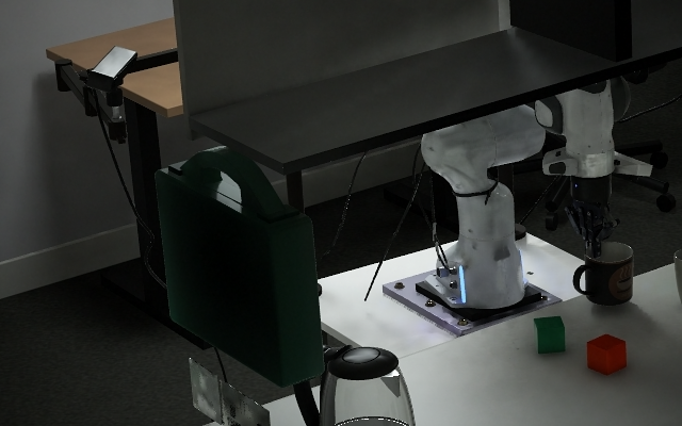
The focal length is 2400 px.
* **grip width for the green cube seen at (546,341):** 0.06 m
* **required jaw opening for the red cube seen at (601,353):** 0.07 m
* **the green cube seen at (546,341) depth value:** 4.28 m
